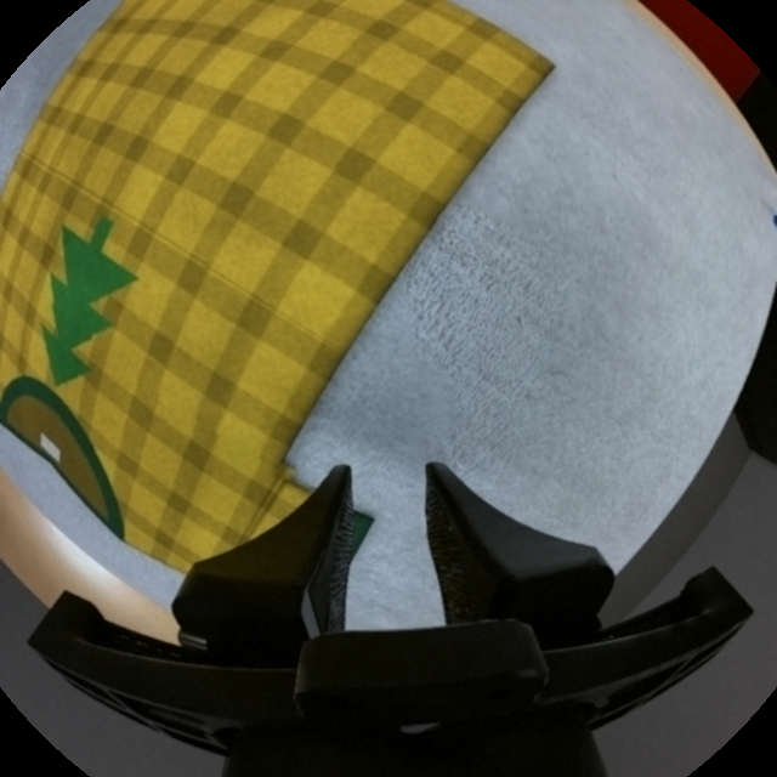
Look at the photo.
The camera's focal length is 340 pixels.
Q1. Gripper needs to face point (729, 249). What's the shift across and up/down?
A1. Right 25.6 cm; up 12.2 cm.

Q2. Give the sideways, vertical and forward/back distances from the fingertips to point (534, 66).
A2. Right 8.2 cm; up 20.0 cm; forward 5.8 cm.

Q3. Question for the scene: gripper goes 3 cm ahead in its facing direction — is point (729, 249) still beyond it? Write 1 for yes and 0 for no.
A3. 1

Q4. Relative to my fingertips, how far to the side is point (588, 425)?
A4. Right 11.7 cm.

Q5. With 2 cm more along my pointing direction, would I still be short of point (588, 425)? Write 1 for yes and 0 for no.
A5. 1

